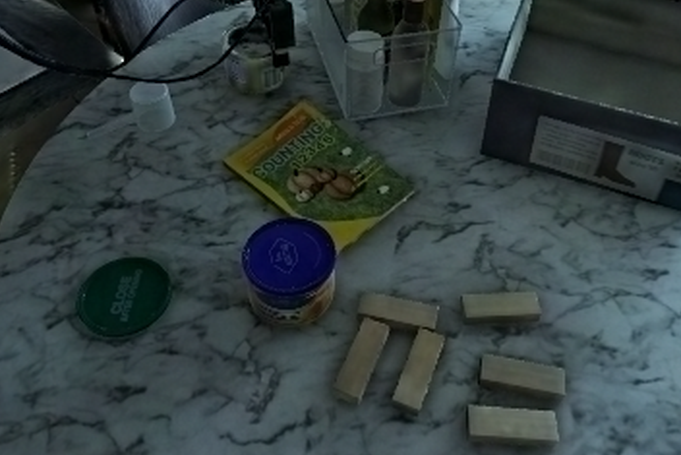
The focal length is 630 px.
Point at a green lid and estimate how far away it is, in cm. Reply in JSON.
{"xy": [124, 287], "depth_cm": 61.7}
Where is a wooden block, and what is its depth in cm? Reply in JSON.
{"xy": [349, 382], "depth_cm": 55.2}
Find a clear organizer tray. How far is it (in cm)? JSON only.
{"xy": [391, 90], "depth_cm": 79.5}
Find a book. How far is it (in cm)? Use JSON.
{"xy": [281, 171], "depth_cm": 73.2}
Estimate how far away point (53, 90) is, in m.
1.250
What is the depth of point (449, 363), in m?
0.587
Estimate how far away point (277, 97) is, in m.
0.840
